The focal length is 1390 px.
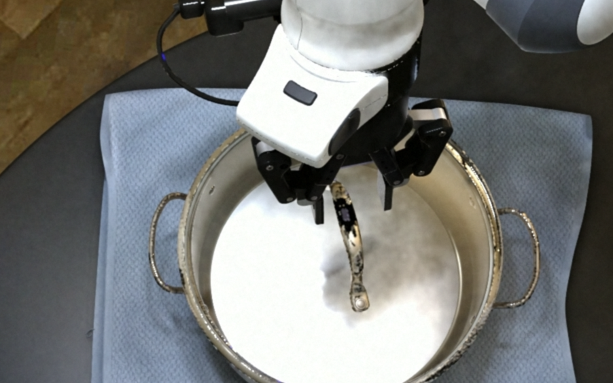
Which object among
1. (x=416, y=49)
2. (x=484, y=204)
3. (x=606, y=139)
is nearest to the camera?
(x=416, y=49)

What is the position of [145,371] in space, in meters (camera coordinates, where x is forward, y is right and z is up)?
(1.168, -0.136, -0.152)

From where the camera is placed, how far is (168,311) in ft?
3.899

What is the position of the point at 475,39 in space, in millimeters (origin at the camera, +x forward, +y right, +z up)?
(1293, 156, 141)

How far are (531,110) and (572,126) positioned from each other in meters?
0.040

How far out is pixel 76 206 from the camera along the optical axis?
1.222m

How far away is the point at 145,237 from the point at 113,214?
1.33 inches

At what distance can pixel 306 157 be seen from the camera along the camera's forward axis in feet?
2.764

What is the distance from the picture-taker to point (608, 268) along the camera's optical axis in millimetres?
1222

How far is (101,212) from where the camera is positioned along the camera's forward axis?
121.9cm

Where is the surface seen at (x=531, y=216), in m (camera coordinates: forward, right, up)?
(1.228, 0.198, -0.022)

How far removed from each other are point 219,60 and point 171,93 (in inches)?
2.43

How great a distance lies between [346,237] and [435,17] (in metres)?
0.345

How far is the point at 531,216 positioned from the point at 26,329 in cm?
44.9

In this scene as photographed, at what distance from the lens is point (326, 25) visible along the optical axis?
80.8 centimetres

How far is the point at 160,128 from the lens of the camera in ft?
4.029

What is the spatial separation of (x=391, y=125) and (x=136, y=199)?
36.4cm

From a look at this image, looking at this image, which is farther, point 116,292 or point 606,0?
point 116,292

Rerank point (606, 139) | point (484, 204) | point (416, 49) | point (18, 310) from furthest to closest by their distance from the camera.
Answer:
point (606, 139) > point (18, 310) > point (484, 204) > point (416, 49)

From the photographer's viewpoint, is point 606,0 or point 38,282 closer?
point 606,0

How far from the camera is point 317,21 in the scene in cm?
80.8

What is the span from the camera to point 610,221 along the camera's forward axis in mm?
1237

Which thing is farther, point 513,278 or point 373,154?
point 513,278
